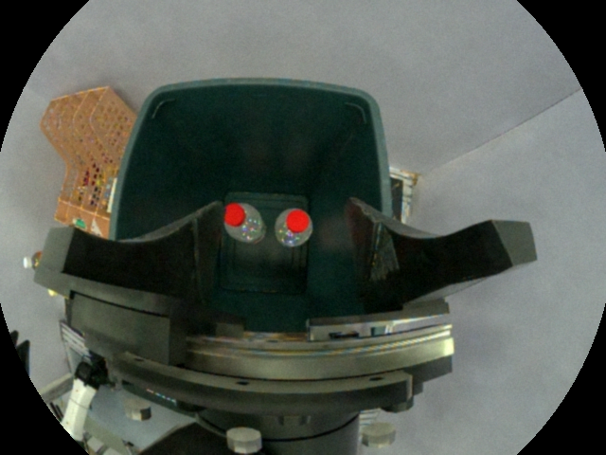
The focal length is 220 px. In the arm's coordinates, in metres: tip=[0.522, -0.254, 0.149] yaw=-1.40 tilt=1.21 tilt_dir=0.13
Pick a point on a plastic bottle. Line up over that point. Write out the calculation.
Plastic bottle: at (254, 233)
Going straight down, the gripper lands at: (280, 227)
Error right in the picture ≈ -0.044 m
Error up in the picture ≈ -0.009 m
Picture right, in the arm's axes = (cos(yaw), sin(yaw)) = (cos(-1.40), sin(-1.40)) = (0.170, -0.985)
Picture up, in the arm's axes = (-sin(yaw), cos(yaw)) = (0.985, 0.170)
Move = error right × picture right + error up × picture up = -0.044 × (0.170, -0.985) + (-0.009) × (0.985, 0.170) = (-0.016, 0.042) m
Target = tip + move = (0.522, -0.254) + (-0.016, 0.042) = (0.506, -0.212) m
Distance to move = √((-0.016)² + 0.042²) = 0.045 m
Lined up already (within 0.02 m)? 0.045 ≥ 0.02, so no
